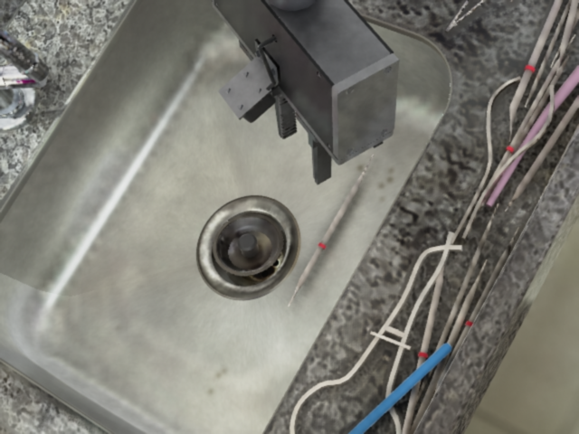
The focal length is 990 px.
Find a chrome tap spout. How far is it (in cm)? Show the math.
Location: (22, 53)
Opposite edges: (13, 65), (27, 47)
Apparent span = √((27 − 13)² + (65 − 47)²) = 23 px
True span ≈ 1.6 cm
Depth = focal length × true span / apparent span = 990 × 1.6 / 23 = 68.9 cm
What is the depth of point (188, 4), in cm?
91.5
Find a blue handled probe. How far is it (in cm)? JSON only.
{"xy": [375, 412], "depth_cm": 66.1}
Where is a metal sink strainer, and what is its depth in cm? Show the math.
Location: (236, 248)
Opposite edges: (212, 244), (283, 244)
Apparent span = 283 − 212 = 71 px
True span ≈ 6.4 cm
Depth = focal length × true span / apparent span = 990 × 6.4 / 71 = 89.2 cm
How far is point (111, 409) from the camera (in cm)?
83.6
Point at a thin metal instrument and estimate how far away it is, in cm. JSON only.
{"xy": [551, 115], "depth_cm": 69.8}
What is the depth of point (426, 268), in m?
0.70
